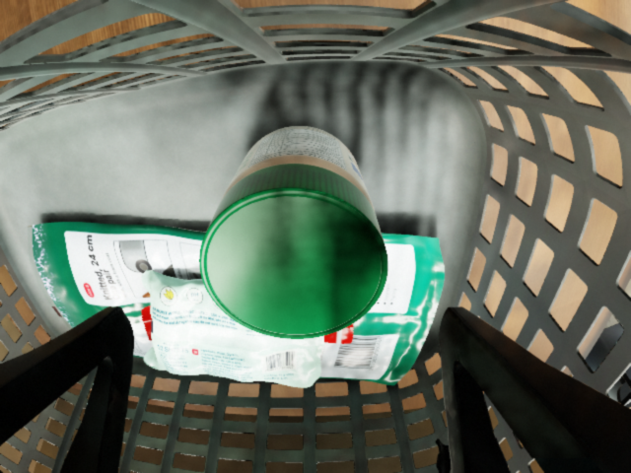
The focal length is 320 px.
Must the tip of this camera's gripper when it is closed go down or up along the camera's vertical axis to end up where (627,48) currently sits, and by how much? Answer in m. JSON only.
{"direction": "up", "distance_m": 0.052}

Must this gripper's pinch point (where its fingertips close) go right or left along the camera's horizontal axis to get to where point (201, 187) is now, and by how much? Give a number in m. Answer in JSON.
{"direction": "left", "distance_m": 0.056}

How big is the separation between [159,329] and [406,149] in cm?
18.6

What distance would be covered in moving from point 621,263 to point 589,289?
0.019m

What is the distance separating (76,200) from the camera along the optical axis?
7.07 inches

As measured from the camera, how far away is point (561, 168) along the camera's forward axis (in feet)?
0.317

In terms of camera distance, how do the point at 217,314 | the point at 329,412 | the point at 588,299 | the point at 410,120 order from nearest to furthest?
the point at 588,299 → the point at 410,120 → the point at 217,314 → the point at 329,412

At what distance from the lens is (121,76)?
85mm

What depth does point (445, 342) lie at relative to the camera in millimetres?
81

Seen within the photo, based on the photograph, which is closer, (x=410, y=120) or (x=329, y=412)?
(x=410, y=120)

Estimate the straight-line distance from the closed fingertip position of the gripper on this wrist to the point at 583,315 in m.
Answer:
0.112

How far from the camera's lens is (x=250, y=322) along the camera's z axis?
0.119m

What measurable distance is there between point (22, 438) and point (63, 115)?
441 millimetres

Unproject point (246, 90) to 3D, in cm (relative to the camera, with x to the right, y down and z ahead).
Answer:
(-3.5, -7.4, 15.0)

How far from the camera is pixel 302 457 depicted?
19.3 centimetres

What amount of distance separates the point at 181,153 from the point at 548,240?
188mm

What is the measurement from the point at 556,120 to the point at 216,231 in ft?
0.770

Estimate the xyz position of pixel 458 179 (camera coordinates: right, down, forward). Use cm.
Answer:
(8.4, -3.3, 17.6)

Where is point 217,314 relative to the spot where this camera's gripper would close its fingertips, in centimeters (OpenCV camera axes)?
(-4.9, 2.1, 10.0)

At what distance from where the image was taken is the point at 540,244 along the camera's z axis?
0.771 ft

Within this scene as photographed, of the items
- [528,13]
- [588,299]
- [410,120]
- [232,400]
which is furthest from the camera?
[232,400]

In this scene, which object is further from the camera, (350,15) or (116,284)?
(116,284)

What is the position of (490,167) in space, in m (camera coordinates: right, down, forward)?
(0.092, -0.036, 0.151)

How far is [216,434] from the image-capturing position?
20.7 centimetres

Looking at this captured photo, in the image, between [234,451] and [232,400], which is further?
[232,400]

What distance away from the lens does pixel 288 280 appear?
0.108 m

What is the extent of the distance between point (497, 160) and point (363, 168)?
10.3 centimetres
